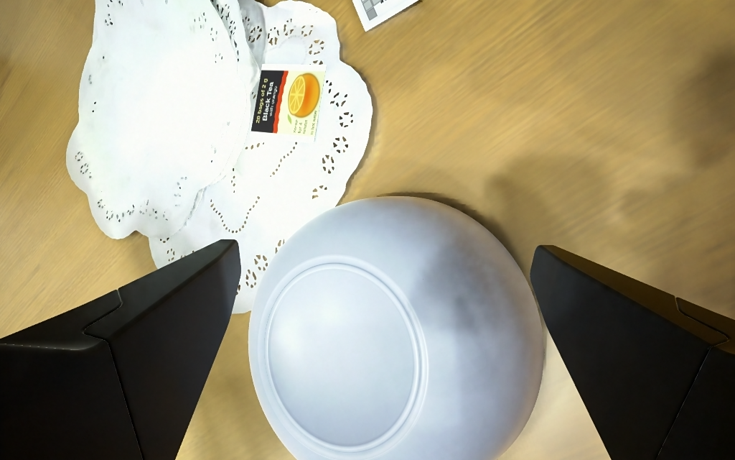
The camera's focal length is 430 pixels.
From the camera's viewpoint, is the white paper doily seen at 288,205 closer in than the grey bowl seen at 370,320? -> Nope
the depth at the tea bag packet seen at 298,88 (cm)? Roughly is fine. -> 31 cm
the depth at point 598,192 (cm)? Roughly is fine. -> 21 cm
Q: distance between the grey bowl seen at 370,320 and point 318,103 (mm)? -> 167 mm
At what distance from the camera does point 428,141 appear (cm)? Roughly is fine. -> 26 cm
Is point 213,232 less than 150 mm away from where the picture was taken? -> Nope
